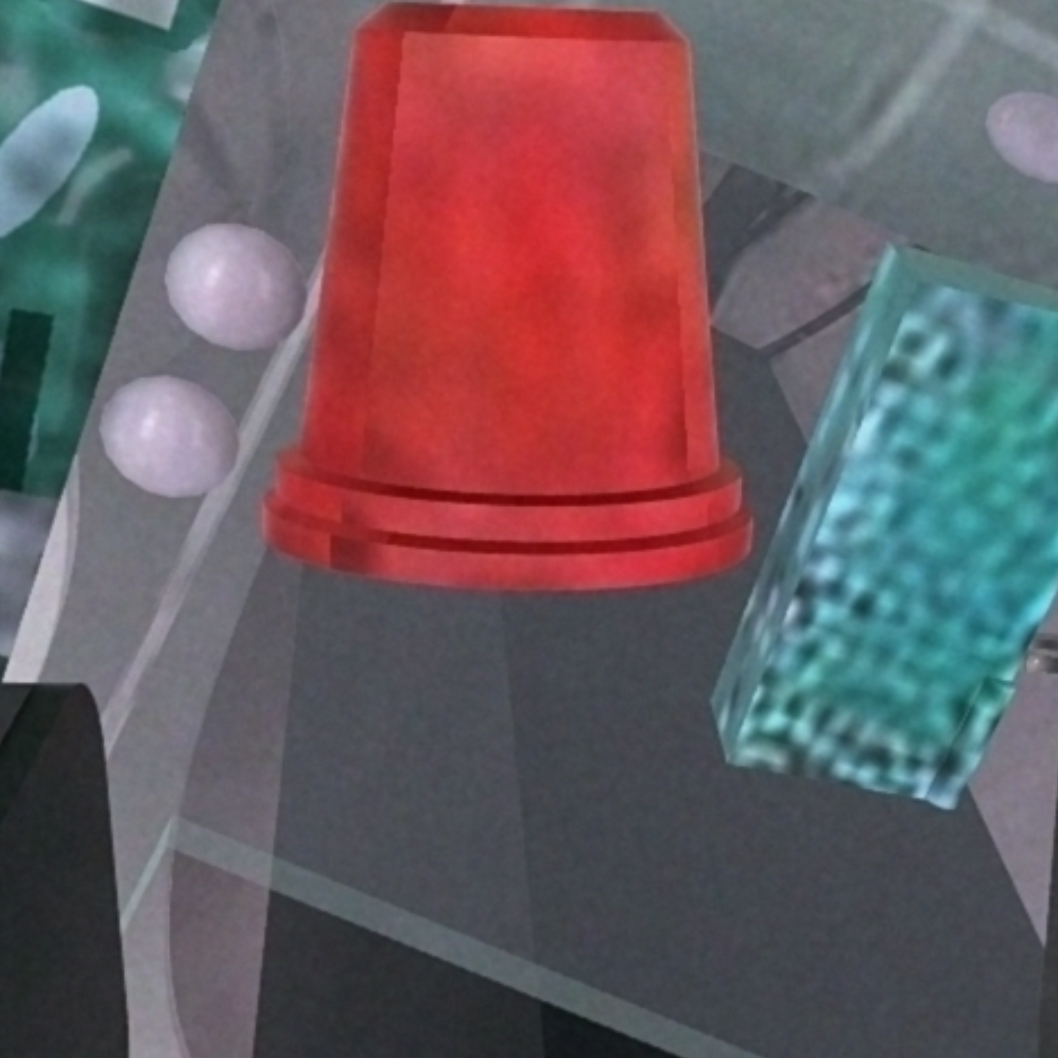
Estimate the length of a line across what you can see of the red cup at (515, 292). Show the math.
True span ≈ 3.2 cm
Endpoints: (504, 589), (527, 7)
Span in the image = √((527 - 504)² + (589 - 7)²) = 582 px
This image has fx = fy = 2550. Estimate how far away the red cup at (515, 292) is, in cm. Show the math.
Depth = focal length · true span / span in the image = 2550 · 3.2 / 582 = 14.0 cm
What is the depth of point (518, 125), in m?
0.140
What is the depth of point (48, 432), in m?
0.161
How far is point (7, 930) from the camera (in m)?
0.089
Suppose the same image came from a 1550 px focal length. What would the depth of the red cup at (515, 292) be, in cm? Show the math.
Depth = focal length · true span / span in the image = 1550 · 3.2 / 582 = 8.5 cm
